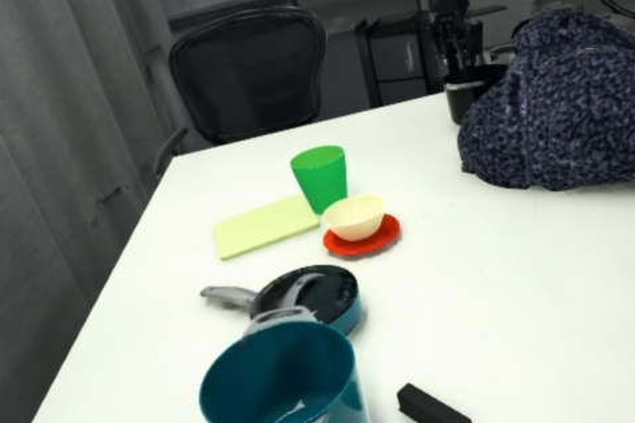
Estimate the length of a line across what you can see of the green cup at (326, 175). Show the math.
Physical size ≈ 7.0 cm
Edges: (300, 189), (346, 166)
Size in the image = √((346 − 300)² + (189 − 166)²) = 51 px
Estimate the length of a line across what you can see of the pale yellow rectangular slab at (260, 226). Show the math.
Physical size ≈ 13.7 cm
Edges: (216, 243), (311, 209)
Size in the image = √((311 − 216)² + (243 − 209)²) = 101 px
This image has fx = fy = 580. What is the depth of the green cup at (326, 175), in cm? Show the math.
Depth = focal length × physical size / size in the image = 580 × 7.0 / 51 = 79.6 cm
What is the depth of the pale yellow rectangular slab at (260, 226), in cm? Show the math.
Depth = focal length × physical size / size in the image = 580 × 13.7 / 101 = 78.7 cm
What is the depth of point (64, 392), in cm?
58.1
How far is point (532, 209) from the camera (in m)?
0.711
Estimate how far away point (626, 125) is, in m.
0.656
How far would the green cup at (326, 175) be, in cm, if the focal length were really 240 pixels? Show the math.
Depth = focal length × physical size / size in the image = 240 × 7.0 / 51 = 32.9 cm
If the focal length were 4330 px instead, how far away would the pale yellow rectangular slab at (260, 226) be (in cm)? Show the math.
Depth = focal length × physical size / size in the image = 4330 × 13.7 / 101 = 587.3 cm
